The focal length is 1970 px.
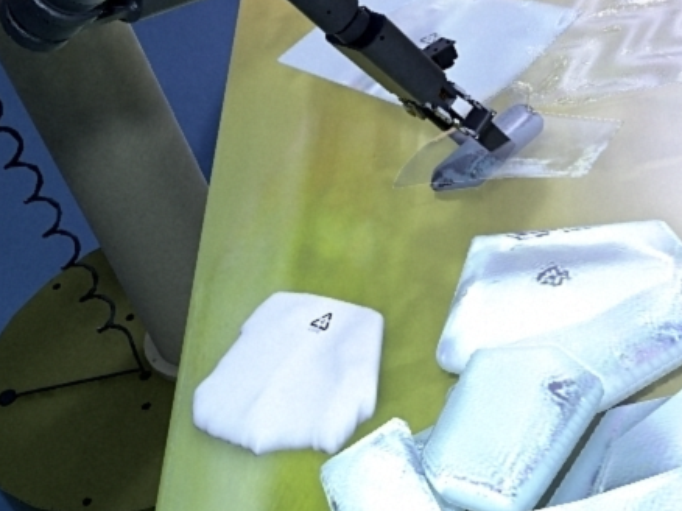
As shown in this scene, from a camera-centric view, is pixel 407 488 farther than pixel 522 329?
No

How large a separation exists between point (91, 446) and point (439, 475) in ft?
3.16

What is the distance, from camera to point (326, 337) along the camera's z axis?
1947 mm

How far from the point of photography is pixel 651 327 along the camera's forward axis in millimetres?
1779

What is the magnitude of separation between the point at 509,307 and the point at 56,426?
95.2 cm

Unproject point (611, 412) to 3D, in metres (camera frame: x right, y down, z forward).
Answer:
(0.241, 0.140, 1.749)

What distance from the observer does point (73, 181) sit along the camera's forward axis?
2.42m

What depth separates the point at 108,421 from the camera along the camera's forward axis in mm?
2606

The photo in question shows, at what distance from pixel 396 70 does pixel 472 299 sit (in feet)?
0.78

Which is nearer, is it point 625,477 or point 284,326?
point 625,477

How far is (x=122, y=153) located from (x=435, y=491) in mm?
785

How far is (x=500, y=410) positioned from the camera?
1747 millimetres

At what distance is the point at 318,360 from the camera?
1.93 meters

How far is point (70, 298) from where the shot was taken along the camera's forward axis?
2824mm

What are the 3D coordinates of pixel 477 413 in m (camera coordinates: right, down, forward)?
(0.122, 0.141, 1.755)

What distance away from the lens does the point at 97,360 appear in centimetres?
270.4

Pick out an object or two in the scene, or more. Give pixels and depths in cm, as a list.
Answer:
- clear plastic wrapper (657, 2): 221.7 cm
